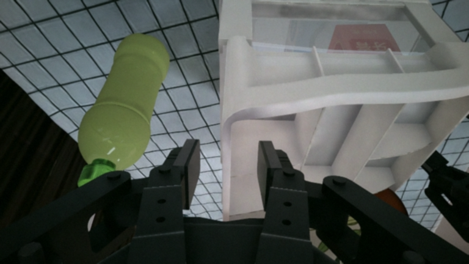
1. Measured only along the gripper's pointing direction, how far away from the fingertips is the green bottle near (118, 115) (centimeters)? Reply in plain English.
The forward distance from the fingertips along the tool axis to the green bottle near (118, 115) is 11.8 cm.
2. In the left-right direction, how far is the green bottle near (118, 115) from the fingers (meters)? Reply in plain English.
Taken left-right from the claw, the green bottle near (118, 115) is located 0.107 m left.
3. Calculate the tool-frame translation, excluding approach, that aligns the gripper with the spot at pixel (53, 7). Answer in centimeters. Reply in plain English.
The alignment correction needed for the spot at pixel (53, 7) in the end effector's frame is 21.7 cm left and 9.8 cm up.
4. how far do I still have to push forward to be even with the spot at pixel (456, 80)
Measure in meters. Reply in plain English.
The along-axis distance from the fingertips to the spot at pixel (456, 80) works out to 0.005 m.
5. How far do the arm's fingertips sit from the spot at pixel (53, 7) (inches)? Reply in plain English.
Measured from the fingertips, the spot at pixel (53, 7) is 13.0 in away.
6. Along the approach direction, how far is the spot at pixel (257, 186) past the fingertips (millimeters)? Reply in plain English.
The forward offset of the spot at pixel (257, 186) from the gripper's fingertips along the approach axis is 74 mm.
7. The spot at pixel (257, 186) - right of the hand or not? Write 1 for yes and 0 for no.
1
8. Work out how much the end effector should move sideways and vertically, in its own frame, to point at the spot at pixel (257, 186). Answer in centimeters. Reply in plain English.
The alignment correction needed for the spot at pixel (257, 186) in the gripper's frame is 2.3 cm right and 5.8 cm down.
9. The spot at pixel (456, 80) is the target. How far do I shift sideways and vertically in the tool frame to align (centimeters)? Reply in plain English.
The alignment correction needed for the spot at pixel (456, 80) in the tool frame is 11.7 cm right and 4.3 cm up.
